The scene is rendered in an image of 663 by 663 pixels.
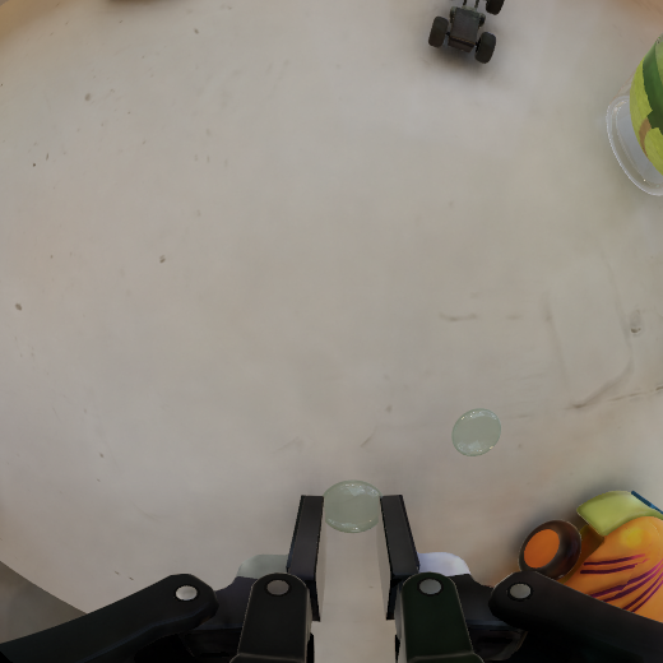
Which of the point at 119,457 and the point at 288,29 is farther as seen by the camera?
the point at 119,457

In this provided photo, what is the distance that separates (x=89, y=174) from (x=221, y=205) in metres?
0.069

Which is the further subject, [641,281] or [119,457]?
[119,457]

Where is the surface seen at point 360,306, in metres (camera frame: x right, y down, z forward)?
(0.010, -0.008, 0.119)

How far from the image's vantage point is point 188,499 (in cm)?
13.4

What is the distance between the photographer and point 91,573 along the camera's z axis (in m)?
0.150

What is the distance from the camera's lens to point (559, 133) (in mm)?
106

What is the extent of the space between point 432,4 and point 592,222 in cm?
11.5

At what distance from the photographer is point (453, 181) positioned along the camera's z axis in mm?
112

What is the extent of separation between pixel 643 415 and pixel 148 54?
0.282 metres

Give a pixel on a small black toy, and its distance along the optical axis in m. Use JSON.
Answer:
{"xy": [466, 17], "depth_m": 0.088}

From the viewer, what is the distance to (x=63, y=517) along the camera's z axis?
0.144 m

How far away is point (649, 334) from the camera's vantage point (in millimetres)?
114

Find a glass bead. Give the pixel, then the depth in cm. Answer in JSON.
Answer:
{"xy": [476, 439], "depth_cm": 11.4}

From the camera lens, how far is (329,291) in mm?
119

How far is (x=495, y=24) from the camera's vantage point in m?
0.100

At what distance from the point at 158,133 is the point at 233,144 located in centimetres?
3.5

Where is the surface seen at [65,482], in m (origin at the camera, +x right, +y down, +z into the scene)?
(-0.136, 0.085, 0.140)
